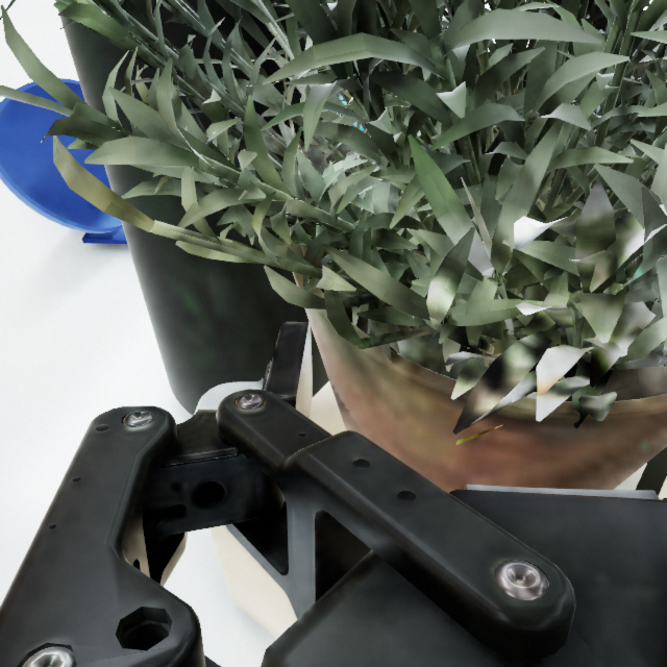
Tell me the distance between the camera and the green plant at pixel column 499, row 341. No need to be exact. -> 9 cm
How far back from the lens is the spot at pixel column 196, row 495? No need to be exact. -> 11 cm
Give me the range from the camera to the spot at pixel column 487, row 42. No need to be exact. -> 11 cm
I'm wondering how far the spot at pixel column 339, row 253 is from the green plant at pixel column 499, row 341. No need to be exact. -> 3 cm
